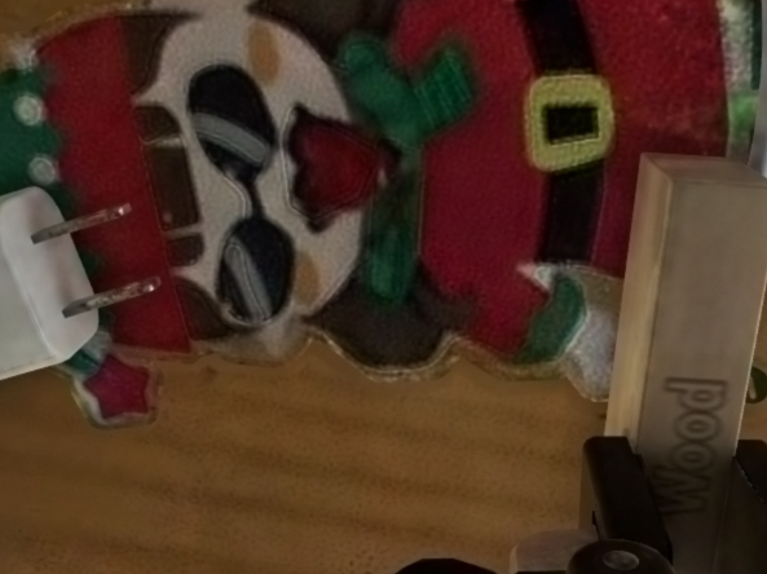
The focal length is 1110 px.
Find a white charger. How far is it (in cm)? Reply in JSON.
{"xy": [36, 295], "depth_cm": 17.3}
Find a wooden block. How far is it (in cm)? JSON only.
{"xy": [673, 279], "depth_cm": 14.7}
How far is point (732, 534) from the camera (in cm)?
15.7
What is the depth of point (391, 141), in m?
0.19
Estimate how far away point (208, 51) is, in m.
0.18
